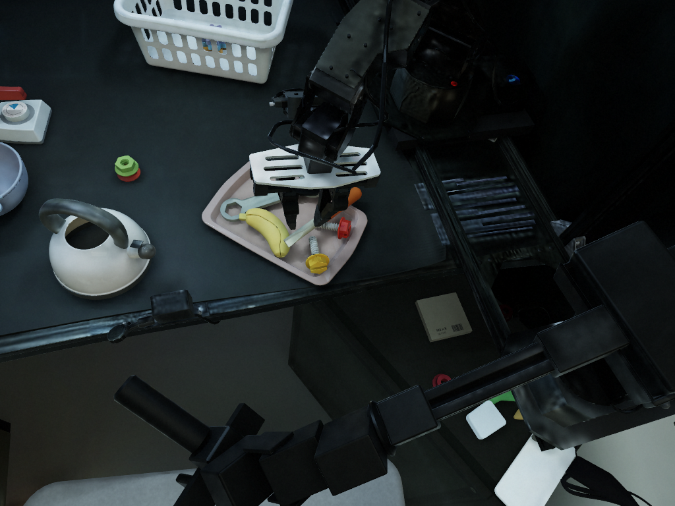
the white kettle located at (94, 257) z distance from camera: 56 centimeters
distance the yellow banana located at (276, 241) to the white kettle located at (94, 257): 23 centimeters
the small white block located at (484, 425) depth (from camera): 72 centimeters
distance camera to the toy screw located at (319, 263): 63 centimeters
lens-to-flat carton located at (445, 322) distance: 81 centimeters
